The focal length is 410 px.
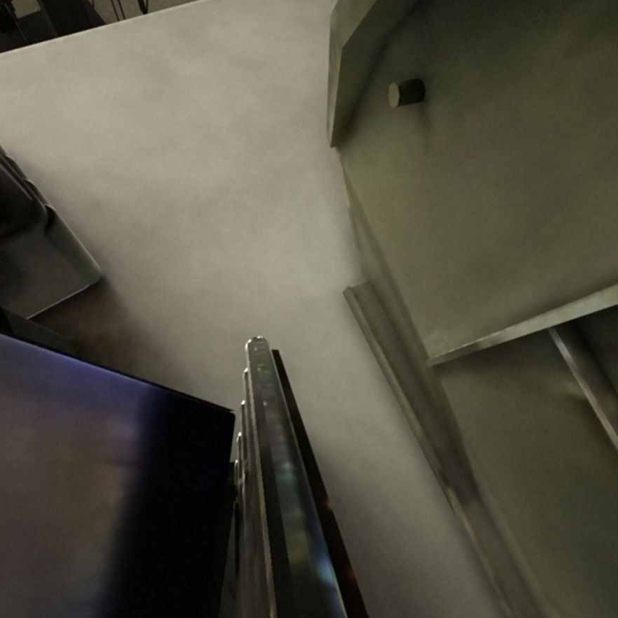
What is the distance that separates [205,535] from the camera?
6.7 cm

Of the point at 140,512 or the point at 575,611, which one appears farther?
the point at 575,611

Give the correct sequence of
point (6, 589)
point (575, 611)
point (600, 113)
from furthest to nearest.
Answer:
1. point (575, 611)
2. point (600, 113)
3. point (6, 589)

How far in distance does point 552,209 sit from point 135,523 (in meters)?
0.097

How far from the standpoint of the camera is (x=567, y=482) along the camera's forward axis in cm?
11.3

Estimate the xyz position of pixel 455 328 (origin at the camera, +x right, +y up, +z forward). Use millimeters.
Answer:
(50, -7, 136)

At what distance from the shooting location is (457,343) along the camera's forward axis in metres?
0.138

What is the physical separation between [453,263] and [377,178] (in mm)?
43

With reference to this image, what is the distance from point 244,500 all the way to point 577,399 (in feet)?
0.278

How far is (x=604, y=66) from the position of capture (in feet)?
0.224

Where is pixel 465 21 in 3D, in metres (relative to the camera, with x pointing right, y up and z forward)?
(0.034, 0.061, 0.090)

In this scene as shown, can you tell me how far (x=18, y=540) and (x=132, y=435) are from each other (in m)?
0.018

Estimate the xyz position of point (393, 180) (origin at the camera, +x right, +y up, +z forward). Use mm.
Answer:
(28, 42, 137)

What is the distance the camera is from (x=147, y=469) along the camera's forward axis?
0.061m

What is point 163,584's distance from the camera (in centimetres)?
5.9

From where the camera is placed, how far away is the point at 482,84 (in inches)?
3.60

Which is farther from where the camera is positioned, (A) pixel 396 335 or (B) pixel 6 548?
(A) pixel 396 335

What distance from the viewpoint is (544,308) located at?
0.098 meters

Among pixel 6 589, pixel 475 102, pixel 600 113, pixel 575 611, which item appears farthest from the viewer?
pixel 575 611

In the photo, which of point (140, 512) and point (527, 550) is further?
point (527, 550)

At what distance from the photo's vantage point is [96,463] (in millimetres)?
55

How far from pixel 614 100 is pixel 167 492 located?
9.7 centimetres

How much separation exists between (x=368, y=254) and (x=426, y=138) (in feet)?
0.215
